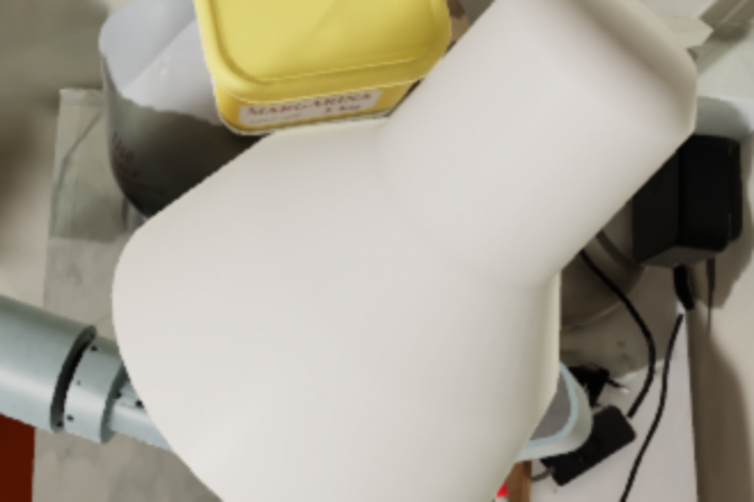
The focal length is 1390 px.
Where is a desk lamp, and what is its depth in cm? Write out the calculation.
Pixel: (335, 285)
Opposite edges: (173, 449), (693, 119)
Size in the image = sqrt((693 - 173)**2 + (449 - 119)**2) = 616 px
Real size ~ 16.2 cm
Distance from the camera = focal length * real size / size in the image = 1390 * 16.2 / 616 = 36.6 cm
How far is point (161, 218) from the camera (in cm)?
42.6
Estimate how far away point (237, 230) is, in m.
0.383
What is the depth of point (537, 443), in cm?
71.9
